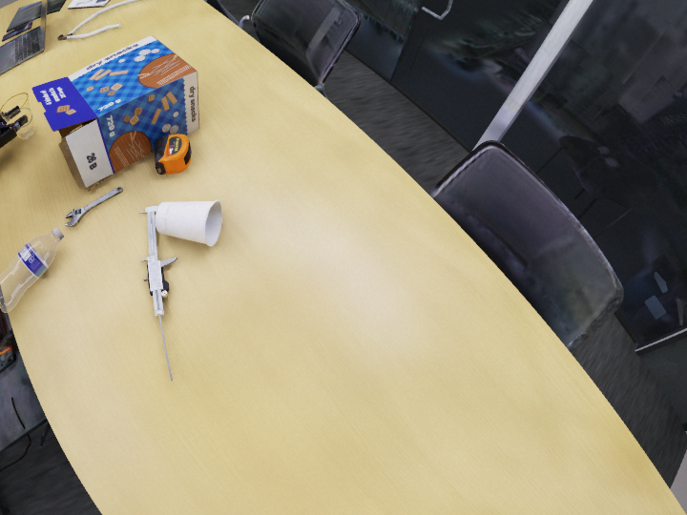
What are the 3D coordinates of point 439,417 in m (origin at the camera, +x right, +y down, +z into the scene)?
(0.169, 0.284, 0.578)

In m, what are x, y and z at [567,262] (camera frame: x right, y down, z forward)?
(0.522, 0.013, 0.725)

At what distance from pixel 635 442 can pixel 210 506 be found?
96.8 centimetres

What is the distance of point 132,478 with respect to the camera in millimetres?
425

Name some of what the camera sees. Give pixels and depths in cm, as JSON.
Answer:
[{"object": "orange tape measure", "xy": [166, 149], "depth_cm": 66.3}, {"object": "silver caliper", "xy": [155, 286], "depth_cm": 56.7}, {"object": "clear plastic bottle", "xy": [28, 257], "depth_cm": 48.0}, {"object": "cardboard box", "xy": [136, 95], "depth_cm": 56.1}, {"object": "white paper cup", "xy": [176, 221], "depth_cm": 58.1}, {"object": "silver wrench", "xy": [74, 220], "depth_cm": 58.7}]

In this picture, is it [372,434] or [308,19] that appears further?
[308,19]

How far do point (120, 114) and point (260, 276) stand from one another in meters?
0.42

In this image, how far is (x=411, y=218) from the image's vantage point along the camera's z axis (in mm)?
768

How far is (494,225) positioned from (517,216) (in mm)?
63

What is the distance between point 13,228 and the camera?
1.812 feet

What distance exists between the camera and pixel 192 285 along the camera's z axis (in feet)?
1.97

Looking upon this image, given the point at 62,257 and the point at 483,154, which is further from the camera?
the point at 483,154

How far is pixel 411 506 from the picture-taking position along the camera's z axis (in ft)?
1.62

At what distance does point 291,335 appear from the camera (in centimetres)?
59.8

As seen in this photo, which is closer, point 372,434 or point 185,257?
point 372,434

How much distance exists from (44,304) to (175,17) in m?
1.09

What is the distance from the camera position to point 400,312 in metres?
0.66

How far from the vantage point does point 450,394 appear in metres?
0.60
